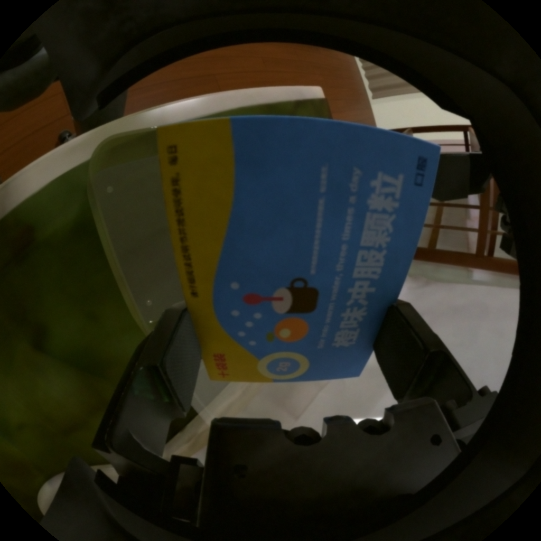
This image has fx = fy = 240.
[request] What's the z-distance of the point at [407, 330] from the camera? (in cm)
[reply] 6.6cm
[request] How far is the point at [228, 68] located from the point at [73, 383]? (in cm)
[reply] 147.5cm
[request] Depth check: is the point at [90, 420] in front of the point at [445, 400] from the camera's point of view? True or false?
[reply] false
[request] Estimate the real-world distance between the point at [481, 117] and the point at [445, 400]. (in cm)
[reply] 7.3cm
[request] does the point at [228, 68] exceed 49cm in distance from the camera
True or false?
[reply] true
[request] checking depth order, the point at [481, 117] or the point at [73, 383] nearer the camera?
[reply] the point at [481, 117]
[request] Work out how far the point at [124, 308] is from the camera's viewpoint. (in cm)
[reply] 20.8cm
